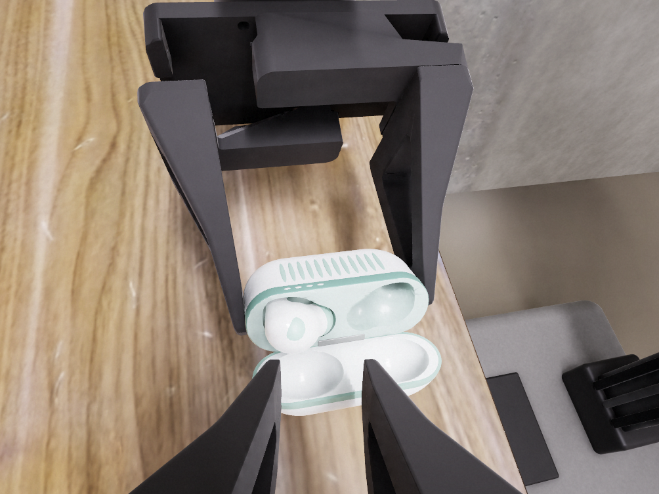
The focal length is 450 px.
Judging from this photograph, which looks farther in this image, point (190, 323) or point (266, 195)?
point (266, 195)

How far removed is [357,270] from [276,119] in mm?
78

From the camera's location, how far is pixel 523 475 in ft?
2.739

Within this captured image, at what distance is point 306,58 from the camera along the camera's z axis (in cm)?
14.2

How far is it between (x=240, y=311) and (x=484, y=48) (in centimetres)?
97.7

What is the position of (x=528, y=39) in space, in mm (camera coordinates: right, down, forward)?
(418, -435, 947)

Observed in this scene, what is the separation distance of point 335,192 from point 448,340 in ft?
0.360

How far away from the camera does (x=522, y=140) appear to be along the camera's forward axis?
4.092 ft

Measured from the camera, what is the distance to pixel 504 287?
4.159ft

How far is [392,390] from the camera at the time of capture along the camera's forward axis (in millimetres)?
92

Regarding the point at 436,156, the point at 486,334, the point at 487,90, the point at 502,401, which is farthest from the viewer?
the point at 487,90

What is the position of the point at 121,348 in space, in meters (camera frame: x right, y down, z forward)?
(-0.100, 0.049, 0.218)

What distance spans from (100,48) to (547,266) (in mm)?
1295

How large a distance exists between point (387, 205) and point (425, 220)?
0.123ft

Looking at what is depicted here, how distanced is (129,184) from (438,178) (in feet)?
0.628

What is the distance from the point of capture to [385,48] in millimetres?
151

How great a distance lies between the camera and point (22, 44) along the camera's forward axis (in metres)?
0.311

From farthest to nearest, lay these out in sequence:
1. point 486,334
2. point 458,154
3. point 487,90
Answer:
point 458,154 > point 487,90 > point 486,334

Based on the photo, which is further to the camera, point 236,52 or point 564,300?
point 564,300

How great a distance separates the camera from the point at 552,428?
0.890 m

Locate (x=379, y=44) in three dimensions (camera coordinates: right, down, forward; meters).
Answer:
(0.017, -0.068, 0.152)

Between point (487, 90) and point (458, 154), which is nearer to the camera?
point (487, 90)

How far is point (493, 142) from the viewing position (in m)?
1.231
